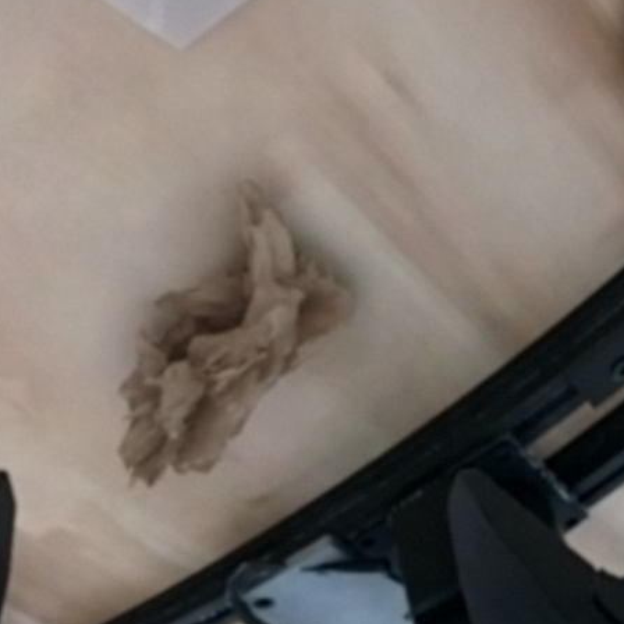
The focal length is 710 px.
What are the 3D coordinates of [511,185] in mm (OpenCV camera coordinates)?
(57, -34, 195)

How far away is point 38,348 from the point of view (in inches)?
8.11

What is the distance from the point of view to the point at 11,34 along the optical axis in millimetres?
153

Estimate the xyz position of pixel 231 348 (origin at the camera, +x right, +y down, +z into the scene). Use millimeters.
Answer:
(-19, 9, 169)

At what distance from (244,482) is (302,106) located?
0.14m

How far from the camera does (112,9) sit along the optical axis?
154 mm

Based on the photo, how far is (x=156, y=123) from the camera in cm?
17.2

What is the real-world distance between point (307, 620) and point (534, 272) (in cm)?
15.6

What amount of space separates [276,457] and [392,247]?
0.286ft

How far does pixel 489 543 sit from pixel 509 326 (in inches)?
4.79

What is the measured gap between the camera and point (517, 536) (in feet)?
0.35

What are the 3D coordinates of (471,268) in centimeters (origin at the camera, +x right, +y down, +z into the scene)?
(4.8, -1.2, 20.9)

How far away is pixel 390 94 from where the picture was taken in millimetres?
176

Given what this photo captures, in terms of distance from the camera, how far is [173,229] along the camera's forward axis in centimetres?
18.9

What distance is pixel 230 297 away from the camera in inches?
7.77

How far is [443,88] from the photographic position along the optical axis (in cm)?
17.7
